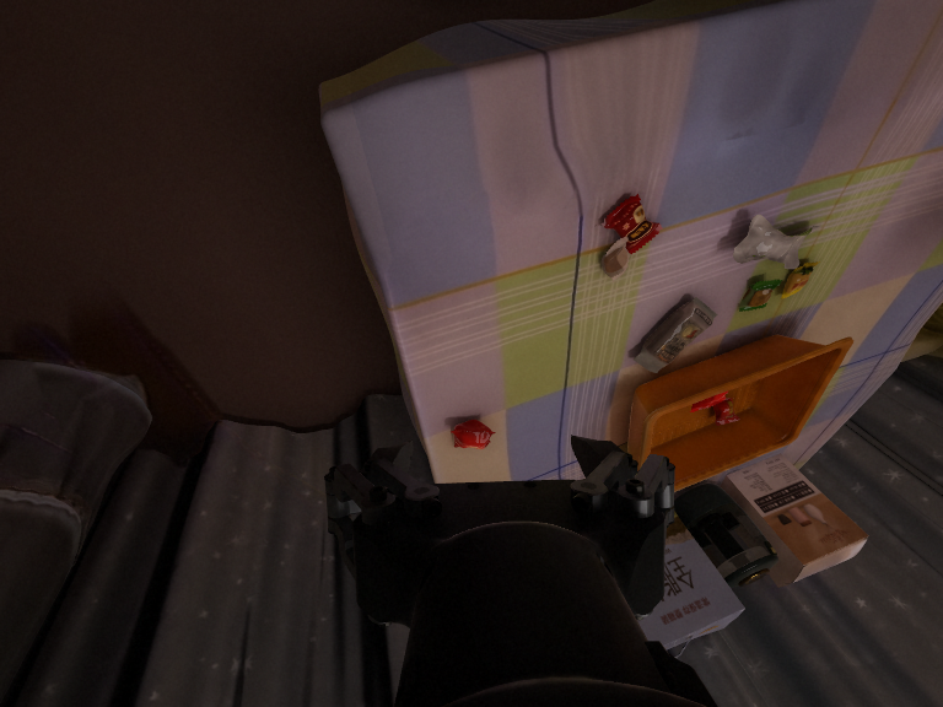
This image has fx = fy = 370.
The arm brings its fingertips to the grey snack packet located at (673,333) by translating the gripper 19.6 centimetres right, 5.8 centimetres up and 16.3 centimetres forward.
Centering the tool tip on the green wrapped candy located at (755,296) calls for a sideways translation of 29.0 centimetres right.
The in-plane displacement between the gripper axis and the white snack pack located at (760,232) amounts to 24.7 centimetres right and 15.0 centimetres up.
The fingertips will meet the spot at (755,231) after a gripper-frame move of 24.1 centimetres right, 15.0 centimetres up and 11.9 centimetres forward.
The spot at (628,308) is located 22.2 centimetres from the end effector's fingertips.
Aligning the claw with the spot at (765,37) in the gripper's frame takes 18.0 centimetres right and 25.5 centimetres up.
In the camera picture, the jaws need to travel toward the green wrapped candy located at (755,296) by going up.
